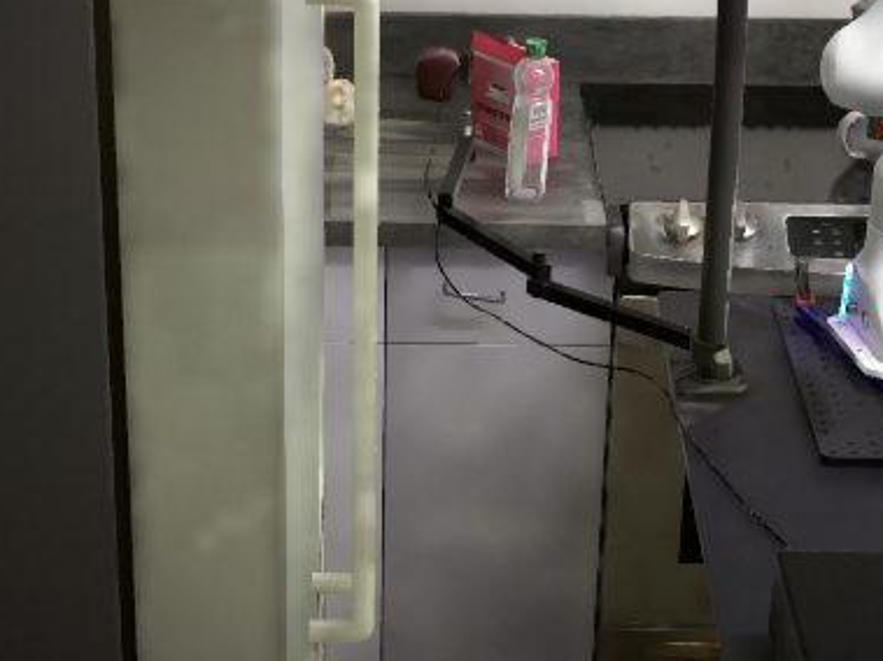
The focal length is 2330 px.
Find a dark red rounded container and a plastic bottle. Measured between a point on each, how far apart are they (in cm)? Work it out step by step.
Dark red rounded container: pixel (446, 61), depth ≈ 364.9 cm
Plastic bottle: pixel (530, 138), depth ≈ 326.4 cm
Difference across the image ≈ 19.1 cm
Depth difference = 364.9 - 326.4 = 38.5 cm
Distance = sqrt(difference across the image^2 + depth difference^2) = sqrt(19.1^2 + 38.5^2) = 43.0 cm
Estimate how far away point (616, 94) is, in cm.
371.7
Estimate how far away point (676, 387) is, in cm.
282.2
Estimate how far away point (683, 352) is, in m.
2.930
